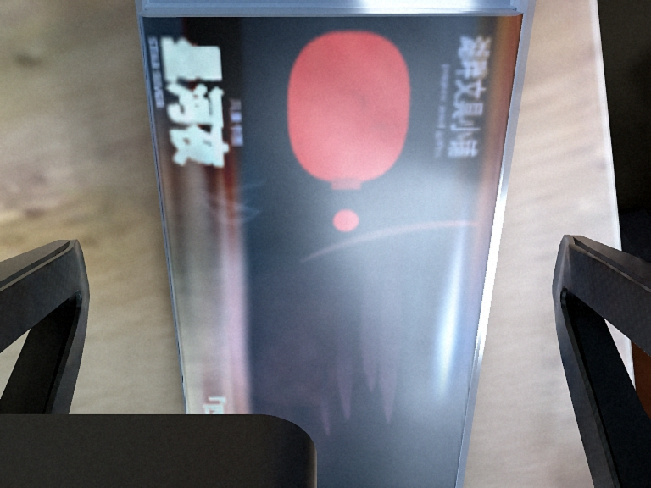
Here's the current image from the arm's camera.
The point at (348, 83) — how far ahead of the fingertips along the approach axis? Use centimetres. 1.9 centimetres
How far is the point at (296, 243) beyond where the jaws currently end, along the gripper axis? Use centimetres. 1.8 centimetres
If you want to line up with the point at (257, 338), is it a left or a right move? left
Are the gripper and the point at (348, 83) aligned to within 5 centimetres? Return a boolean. true
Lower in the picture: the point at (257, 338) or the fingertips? the point at (257, 338)
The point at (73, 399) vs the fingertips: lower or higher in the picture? lower
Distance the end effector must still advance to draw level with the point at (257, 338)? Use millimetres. 18 millimetres
